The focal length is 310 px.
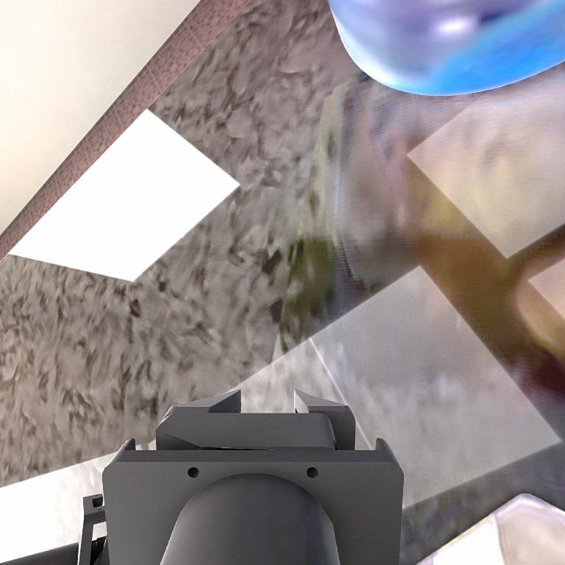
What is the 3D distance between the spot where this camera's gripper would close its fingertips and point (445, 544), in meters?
0.162

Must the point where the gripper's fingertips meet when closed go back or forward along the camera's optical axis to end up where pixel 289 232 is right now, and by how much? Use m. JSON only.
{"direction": "forward", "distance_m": 0.117}

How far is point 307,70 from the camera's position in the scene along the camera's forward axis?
358 millimetres

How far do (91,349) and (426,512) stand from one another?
1.423ft

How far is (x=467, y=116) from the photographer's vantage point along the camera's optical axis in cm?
26.8

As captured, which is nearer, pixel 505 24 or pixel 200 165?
pixel 505 24

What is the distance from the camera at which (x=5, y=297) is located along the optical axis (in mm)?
582

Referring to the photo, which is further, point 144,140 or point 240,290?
point 144,140

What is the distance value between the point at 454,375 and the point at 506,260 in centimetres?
9.5

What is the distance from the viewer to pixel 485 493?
0.214m

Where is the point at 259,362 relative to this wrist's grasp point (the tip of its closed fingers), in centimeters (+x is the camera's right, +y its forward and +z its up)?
(-1.3, 10.3, -0.2)

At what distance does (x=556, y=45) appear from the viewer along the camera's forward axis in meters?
0.208

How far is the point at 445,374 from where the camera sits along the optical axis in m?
0.239

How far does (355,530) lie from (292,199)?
28.6 cm

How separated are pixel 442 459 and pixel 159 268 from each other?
0.361 metres

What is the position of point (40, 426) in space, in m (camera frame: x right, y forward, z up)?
(-0.355, 0.457, -0.211)

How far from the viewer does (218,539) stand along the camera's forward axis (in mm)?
83

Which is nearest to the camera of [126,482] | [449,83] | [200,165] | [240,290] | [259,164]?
[126,482]

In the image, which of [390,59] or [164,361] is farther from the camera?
[164,361]

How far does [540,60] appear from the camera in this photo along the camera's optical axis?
21.8 centimetres

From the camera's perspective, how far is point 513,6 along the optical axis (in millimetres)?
184

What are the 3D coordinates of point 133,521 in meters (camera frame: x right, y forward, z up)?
(-0.051, 0.108, -0.083)

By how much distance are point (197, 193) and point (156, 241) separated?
0.086m

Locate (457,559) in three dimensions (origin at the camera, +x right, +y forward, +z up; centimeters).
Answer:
(11.9, 21.3, -18.8)

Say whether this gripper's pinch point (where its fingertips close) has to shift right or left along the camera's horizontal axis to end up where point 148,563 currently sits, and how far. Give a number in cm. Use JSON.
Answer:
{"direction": "left", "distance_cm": 3.7}

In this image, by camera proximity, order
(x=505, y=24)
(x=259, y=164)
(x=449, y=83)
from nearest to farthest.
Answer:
(x=505, y=24), (x=449, y=83), (x=259, y=164)

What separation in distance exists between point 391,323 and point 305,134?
222 millimetres
